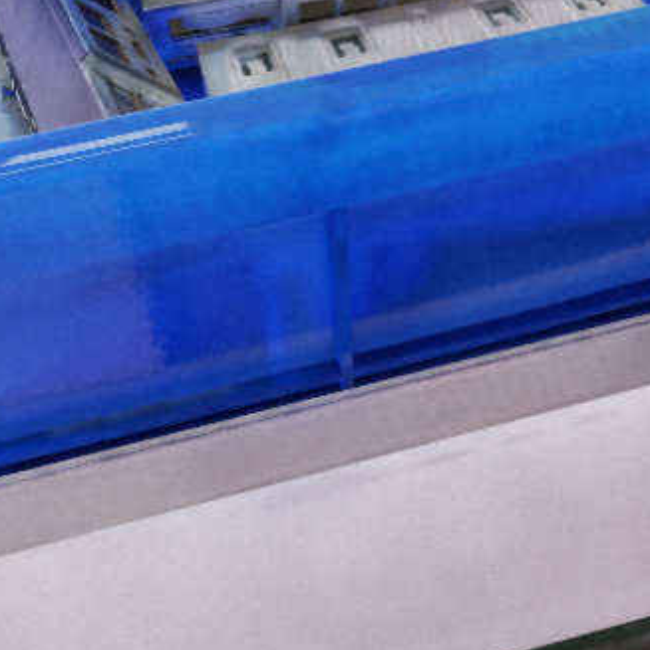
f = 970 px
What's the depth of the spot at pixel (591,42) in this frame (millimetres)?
roughly 127 mm
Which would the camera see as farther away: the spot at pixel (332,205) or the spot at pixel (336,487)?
the spot at pixel (336,487)
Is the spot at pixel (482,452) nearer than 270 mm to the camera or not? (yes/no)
no
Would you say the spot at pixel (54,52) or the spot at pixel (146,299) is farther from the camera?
the spot at pixel (54,52)
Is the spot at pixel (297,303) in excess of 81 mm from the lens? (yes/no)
yes
